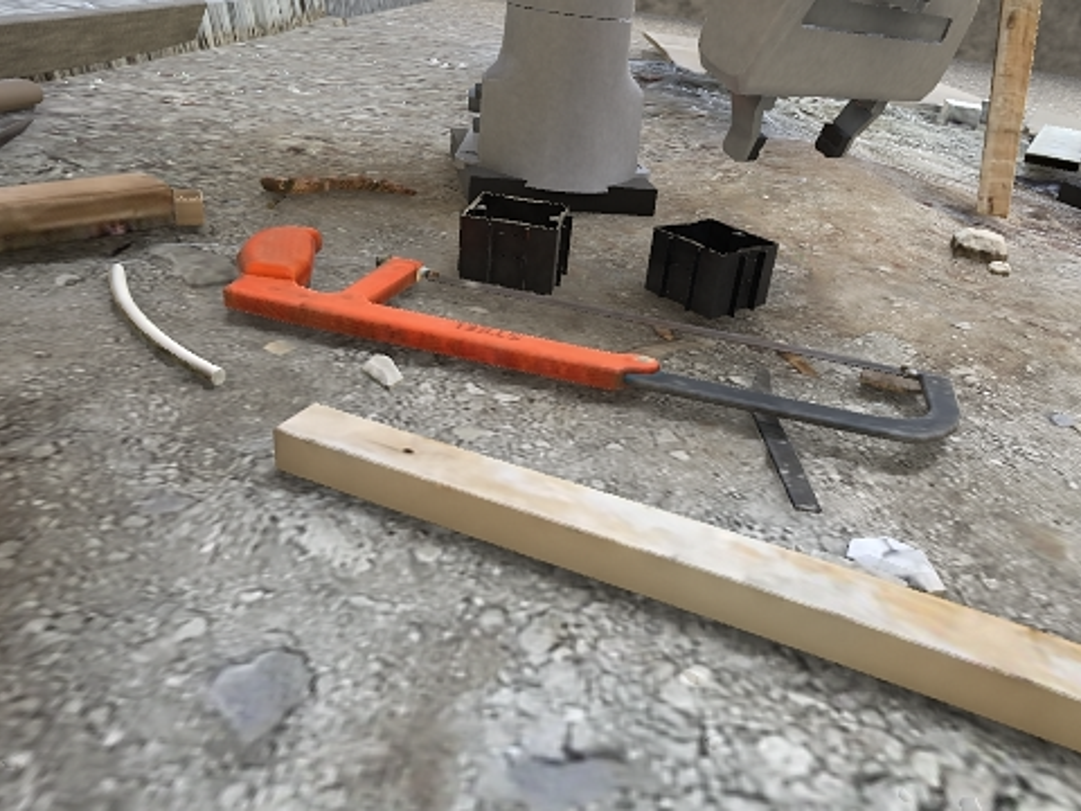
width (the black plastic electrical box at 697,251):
87 mm.
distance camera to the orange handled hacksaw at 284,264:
489 mm.
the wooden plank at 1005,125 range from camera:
817 mm.
